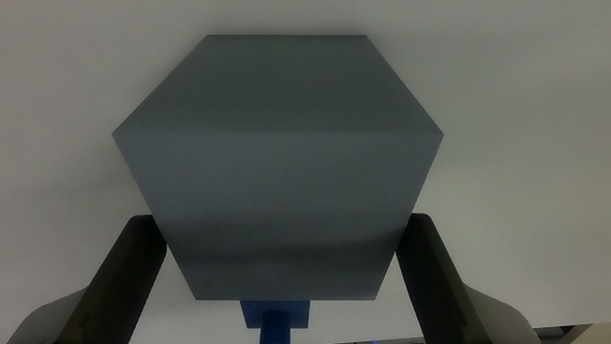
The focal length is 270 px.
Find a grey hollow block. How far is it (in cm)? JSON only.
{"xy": [315, 172], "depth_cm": 7.1}
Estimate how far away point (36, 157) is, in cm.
18.5
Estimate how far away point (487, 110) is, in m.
0.16
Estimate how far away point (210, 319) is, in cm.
35.6
